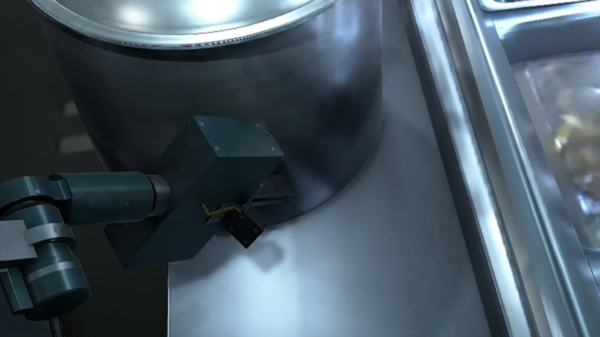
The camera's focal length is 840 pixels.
<question>Between the spot at (423, 118) and the spot at (351, 114), how far is it? Answer in centimetres.</question>
<answer>17cm</answer>
<question>Estimate the true distance between the spot at (369, 256) and the spot at (173, 178). Answer in centimetres.</question>
<answer>29cm</answer>
<question>Which of these is closer to the viewer: the spot at (266, 154) or the spot at (369, 256)?</question>
<answer>the spot at (266, 154)</answer>
